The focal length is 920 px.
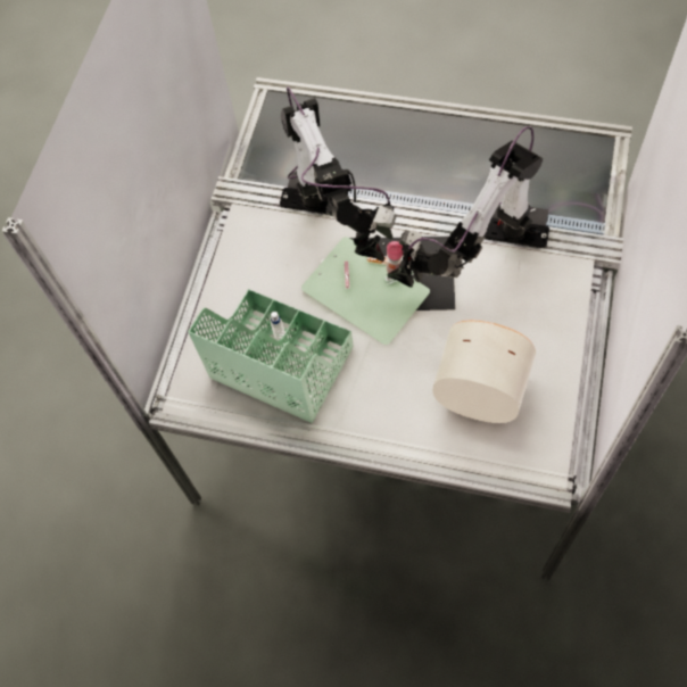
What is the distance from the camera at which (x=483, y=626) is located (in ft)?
9.75

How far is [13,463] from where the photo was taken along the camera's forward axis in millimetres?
3323

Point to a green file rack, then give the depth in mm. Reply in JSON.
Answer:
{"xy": [284, 381], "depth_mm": 2313}

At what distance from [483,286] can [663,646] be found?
51.08 inches

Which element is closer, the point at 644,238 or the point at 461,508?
the point at 644,238

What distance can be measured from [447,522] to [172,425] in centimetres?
108.6

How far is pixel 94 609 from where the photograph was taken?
3073 mm

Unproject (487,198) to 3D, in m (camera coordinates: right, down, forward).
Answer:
(0.365, -0.368, 2.345)

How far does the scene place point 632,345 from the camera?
2.16 metres

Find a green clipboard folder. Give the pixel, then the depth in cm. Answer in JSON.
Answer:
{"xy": [374, 301], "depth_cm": 264.5}

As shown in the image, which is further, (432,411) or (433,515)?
(433,515)

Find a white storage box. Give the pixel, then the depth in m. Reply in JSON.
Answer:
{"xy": [477, 369], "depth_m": 2.266}

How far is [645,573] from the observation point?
9.887ft

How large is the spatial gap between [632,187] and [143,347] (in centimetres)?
147.7

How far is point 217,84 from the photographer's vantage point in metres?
2.75

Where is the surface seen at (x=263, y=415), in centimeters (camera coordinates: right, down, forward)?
(-21.9, 19.7, 251.9)

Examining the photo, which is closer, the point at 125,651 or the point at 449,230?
the point at 449,230

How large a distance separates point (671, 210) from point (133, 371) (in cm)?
140.8

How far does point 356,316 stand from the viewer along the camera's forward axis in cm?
262.9

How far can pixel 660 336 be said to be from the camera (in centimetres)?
183.2
